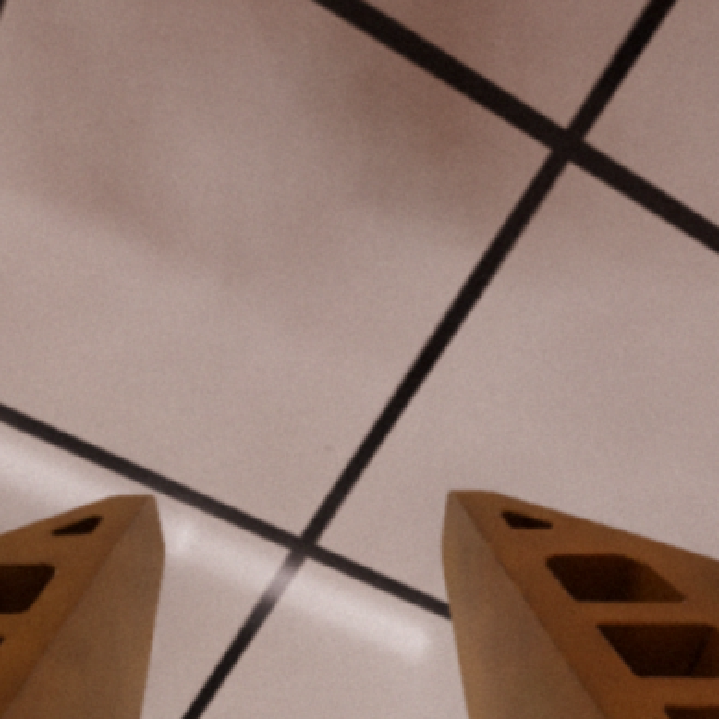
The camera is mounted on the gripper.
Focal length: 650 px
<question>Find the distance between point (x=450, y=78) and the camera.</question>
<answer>Roughly 0.117 meters</answer>
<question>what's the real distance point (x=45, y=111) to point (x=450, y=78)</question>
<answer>Roughly 0.072 meters</answer>
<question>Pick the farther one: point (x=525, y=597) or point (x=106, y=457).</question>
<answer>Point (x=106, y=457)</answer>
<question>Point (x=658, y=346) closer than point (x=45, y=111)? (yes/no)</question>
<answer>No</answer>
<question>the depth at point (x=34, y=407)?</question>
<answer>Roughly 0.129 meters</answer>
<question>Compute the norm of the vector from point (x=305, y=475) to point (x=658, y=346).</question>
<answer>Roughly 0.078 meters</answer>
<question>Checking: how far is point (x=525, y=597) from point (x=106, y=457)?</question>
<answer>Roughly 0.100 meters</answer>
